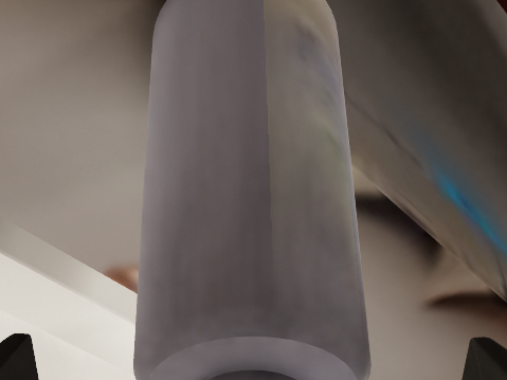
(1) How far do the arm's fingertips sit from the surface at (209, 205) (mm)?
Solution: 28 mm
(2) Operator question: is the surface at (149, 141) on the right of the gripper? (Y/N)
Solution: N
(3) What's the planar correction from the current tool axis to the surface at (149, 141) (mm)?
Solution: left by 21 mm / up by 16 mm
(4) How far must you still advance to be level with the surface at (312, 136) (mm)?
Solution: 38 mm
